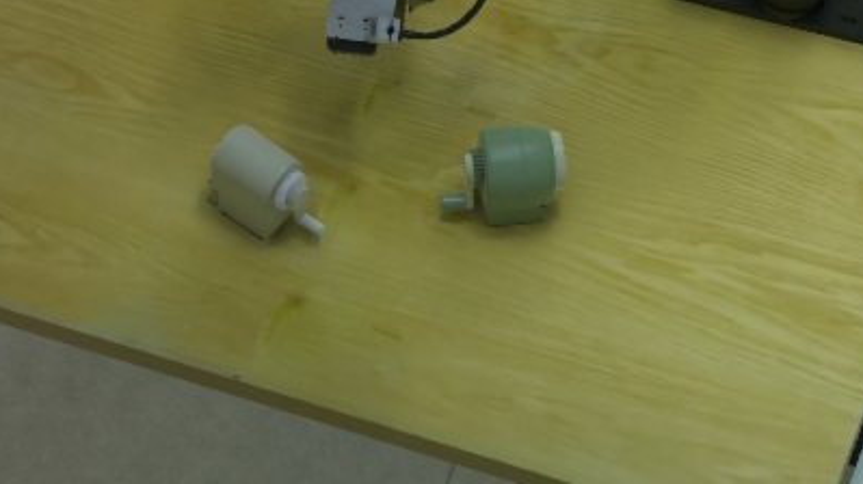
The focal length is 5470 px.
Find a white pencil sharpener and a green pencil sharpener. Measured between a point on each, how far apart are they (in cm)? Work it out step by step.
White pencil sharpener: at (239, 167), depth ≈ 443.6 cm
Green pencil sharpener: at (522, 184), depth ≈ 444.4 cm
Gap in the image plane ≈ 23.0 cm
Depth gap = 444.4 − 443.6 = 0.8 cm
Straight-line distance = √(gap in the image plane² + depth gap²) = √(23.0² + 0.8²) = 23.0 cm
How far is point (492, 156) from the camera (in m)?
4.438
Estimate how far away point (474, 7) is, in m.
4.412
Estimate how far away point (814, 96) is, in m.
4.569
